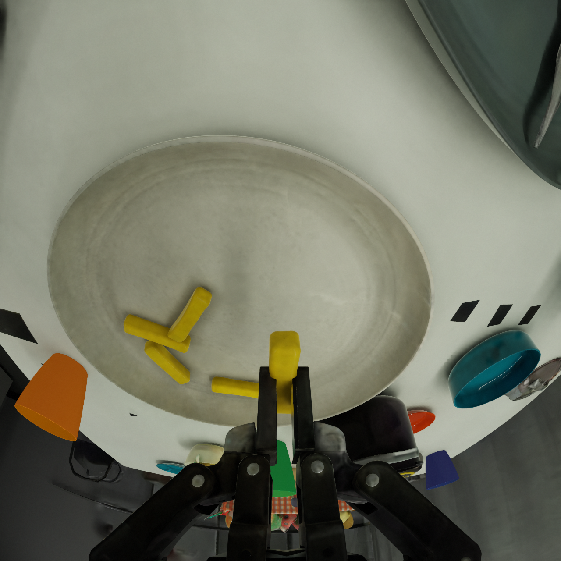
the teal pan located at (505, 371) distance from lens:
0.261 m
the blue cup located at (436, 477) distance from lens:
0.443 m
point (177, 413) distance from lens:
0.236 m
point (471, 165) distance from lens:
0.129 m
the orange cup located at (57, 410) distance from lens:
0.196 m
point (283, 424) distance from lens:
0.245 m
